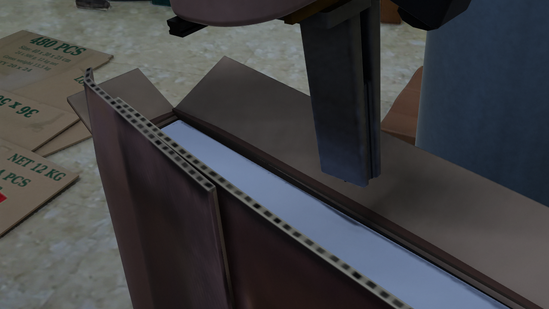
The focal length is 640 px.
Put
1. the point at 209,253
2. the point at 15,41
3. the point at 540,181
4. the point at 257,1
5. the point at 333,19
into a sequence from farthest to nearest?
the point at 15,41, the point at 540,181, the point at 209,253, the point at 333,19, the point at 257,1

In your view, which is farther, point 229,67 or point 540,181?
point 540,181

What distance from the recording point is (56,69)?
1.86 metres

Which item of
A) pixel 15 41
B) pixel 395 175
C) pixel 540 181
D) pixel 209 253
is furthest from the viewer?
pixel 15 41

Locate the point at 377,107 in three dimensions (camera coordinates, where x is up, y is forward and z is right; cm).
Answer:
(2.0, 27.7, 4.5)

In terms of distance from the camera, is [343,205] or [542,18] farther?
[542,18]

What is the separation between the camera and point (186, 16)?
0.676ft

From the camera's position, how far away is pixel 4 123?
160.3 cm

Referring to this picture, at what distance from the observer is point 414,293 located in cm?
28.7

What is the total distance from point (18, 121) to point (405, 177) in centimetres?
146.2

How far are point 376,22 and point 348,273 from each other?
0.334 feet

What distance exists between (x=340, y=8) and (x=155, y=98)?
0.741 feet

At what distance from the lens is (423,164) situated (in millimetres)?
339

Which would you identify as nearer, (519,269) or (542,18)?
(519,269)

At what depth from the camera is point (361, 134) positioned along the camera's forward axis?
27.4 cm

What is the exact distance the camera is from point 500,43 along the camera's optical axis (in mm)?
442

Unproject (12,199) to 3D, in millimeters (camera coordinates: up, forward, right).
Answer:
(-97, 1358, -559)

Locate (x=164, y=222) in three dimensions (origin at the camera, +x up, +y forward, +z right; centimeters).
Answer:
(-3.5, 32.5, -5.6)

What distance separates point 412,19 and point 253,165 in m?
0.17

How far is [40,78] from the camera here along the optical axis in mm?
1815

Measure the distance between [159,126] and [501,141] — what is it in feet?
0.84

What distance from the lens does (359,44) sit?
25.4cm

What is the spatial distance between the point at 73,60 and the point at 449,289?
1.78 meters
